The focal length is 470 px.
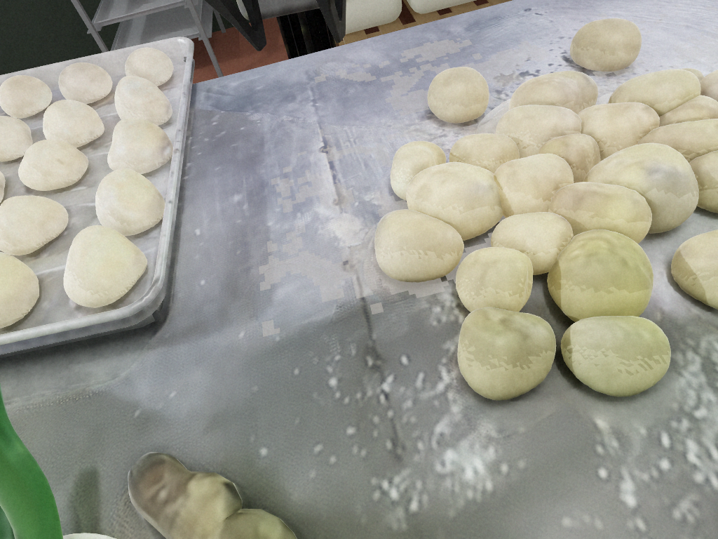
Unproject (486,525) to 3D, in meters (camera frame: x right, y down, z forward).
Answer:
(0.075, 0.150, 0.274)

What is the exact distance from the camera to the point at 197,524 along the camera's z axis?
0.927 feet

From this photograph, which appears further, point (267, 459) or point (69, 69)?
point (69, 69)

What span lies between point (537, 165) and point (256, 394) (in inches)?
11.21

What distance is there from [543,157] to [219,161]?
35.3 cm

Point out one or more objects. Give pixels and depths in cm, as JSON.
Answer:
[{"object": "tray dough ball", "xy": [41, 227], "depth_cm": 44.2}, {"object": "heap dough ball", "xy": [509, 341], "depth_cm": 29.6}, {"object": "pale dough ball", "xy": [464, 85], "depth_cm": 47.8}]

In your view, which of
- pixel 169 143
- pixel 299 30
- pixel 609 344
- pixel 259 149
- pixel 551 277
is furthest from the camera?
pixel 299 30

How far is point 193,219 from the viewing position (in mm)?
486

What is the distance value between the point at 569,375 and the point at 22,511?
0.31 metres

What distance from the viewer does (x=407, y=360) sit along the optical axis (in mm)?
347

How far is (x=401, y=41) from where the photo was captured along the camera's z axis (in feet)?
2.12

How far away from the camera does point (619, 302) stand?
12.14 inches

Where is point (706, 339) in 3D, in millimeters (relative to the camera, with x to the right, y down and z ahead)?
(239, 48, 320)

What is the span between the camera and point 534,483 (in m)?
0.28

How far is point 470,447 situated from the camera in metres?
0.30

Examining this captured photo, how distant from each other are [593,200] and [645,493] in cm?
19.7

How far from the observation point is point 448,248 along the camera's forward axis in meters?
0.37

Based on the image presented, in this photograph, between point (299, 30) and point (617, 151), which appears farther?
point (299, 30)
